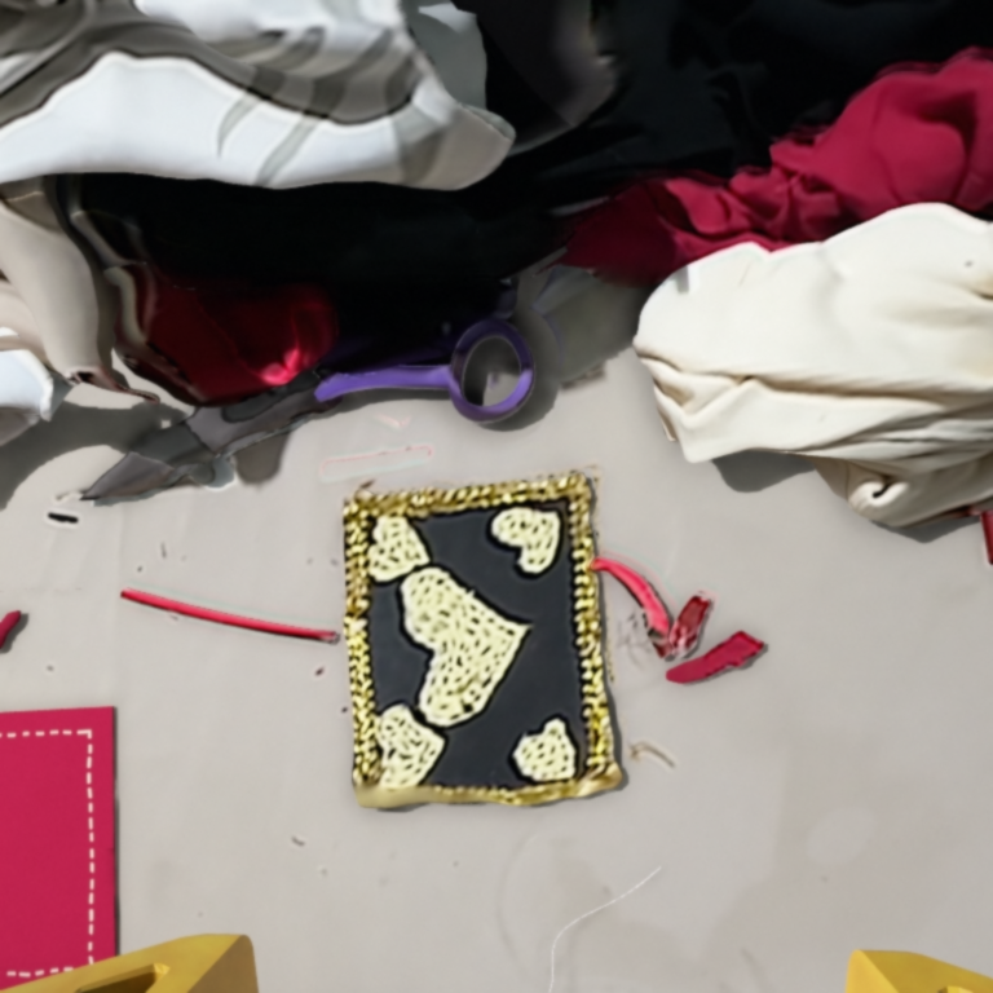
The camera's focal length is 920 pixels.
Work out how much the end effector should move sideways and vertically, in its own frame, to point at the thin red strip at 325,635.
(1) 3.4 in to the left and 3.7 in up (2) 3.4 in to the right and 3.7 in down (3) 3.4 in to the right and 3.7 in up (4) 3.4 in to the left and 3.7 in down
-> (4) 3.4 in to the left and 3.7 in down
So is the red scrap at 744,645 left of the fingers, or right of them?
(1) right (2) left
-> (1) right
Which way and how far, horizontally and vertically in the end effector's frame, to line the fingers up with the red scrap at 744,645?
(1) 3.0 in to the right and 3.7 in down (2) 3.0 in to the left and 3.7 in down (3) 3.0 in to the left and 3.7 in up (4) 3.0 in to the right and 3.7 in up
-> (1) 3.0 in to the right and 3.7 in down
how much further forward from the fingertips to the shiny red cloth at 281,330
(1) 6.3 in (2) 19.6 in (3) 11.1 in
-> (3) 11.1 in
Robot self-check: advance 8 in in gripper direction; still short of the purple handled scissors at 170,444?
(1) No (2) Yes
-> (2) Yes
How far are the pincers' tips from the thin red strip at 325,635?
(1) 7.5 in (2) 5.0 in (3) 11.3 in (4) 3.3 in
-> (3) 11.3 in
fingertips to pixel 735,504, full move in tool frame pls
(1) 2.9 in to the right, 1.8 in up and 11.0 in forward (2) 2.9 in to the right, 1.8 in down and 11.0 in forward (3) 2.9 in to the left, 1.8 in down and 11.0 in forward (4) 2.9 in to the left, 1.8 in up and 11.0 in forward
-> (2) 2.9 in to the right, 1.8 in down and 11.0 in forward
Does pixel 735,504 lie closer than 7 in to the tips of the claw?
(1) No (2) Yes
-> (1) No
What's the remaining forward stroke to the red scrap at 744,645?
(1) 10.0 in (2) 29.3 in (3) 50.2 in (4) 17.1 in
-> (1) 10.0 in
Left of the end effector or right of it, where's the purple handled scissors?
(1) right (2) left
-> (2) left
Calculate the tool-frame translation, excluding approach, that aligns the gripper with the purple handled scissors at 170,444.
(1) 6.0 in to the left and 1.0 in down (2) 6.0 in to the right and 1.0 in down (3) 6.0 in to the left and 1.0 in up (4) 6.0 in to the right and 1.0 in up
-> (1) 6.0 in to the left and 1.0 in down
